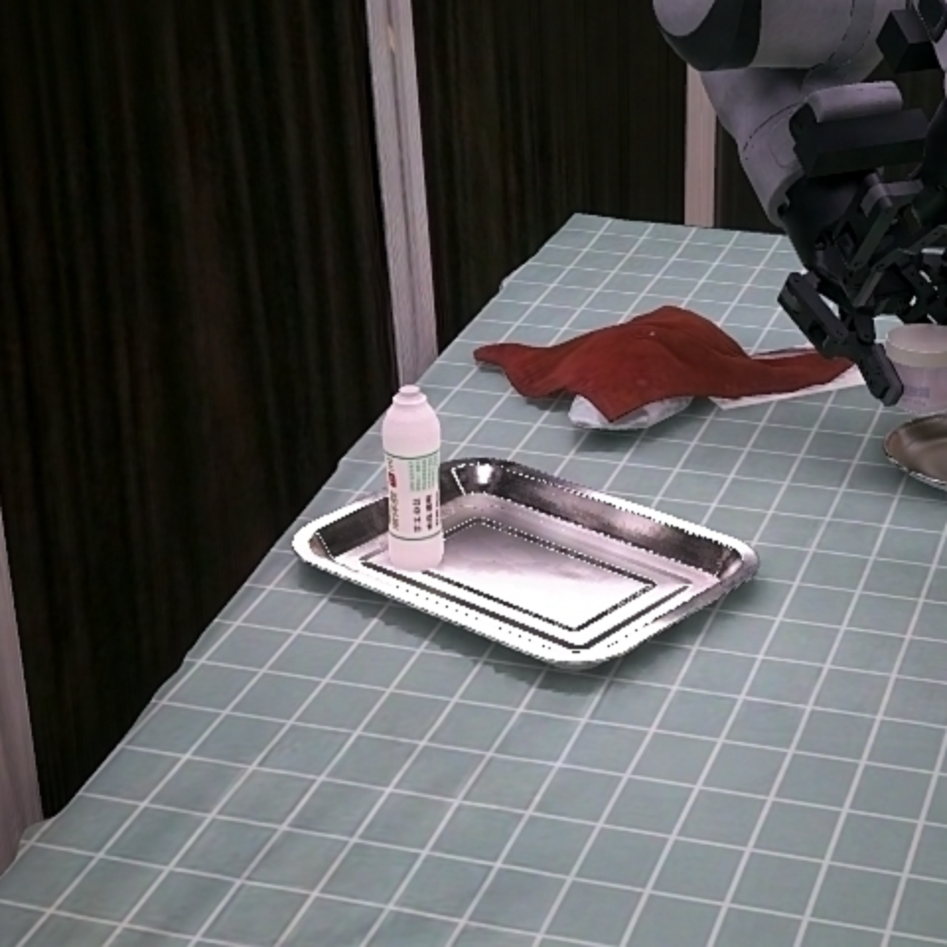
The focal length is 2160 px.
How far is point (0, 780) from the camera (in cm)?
139.4
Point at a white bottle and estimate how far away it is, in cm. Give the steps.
Position in the image: (417, 529)
Opposite edges: (389, 488), (437, 486)
Size in the image = √((437 - 389)² + (488 - 486)²) = 48 px
Actual size ≈ 2.9 cm
Distance from the camera = focal length · actual size / size in the image = 2160 · 2.9 / 48 = 130.5 cm
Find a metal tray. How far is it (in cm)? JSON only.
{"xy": [586, 606], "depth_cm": 129.1}
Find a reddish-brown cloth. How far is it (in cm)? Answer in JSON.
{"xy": [663, 358], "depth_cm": 155.5}
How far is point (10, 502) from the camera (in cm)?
187.1
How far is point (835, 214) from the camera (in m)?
1.447
